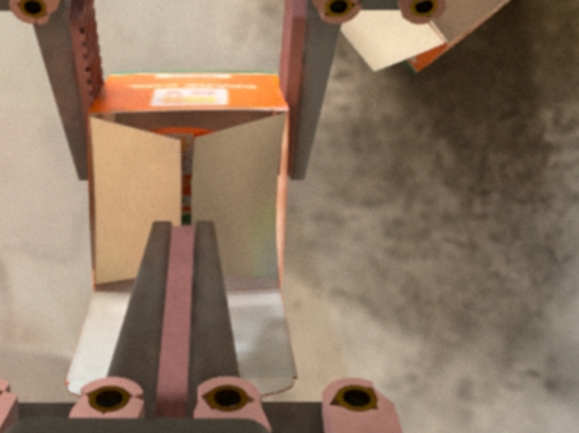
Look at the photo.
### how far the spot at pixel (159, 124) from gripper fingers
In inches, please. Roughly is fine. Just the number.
3

